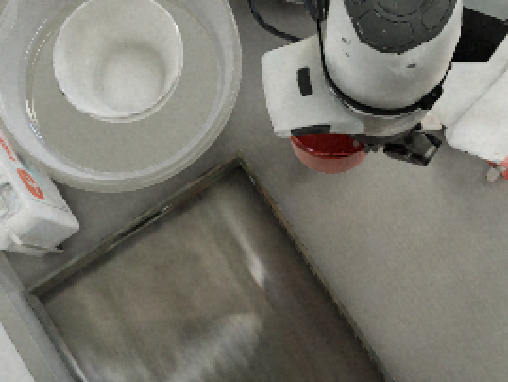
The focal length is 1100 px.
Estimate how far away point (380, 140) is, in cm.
86.6
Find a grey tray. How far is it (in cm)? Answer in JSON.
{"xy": [152, 339], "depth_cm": 111.5}
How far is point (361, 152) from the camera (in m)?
1.015
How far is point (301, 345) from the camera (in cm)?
109.2
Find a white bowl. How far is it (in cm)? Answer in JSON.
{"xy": [118, 34], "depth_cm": 114.1}
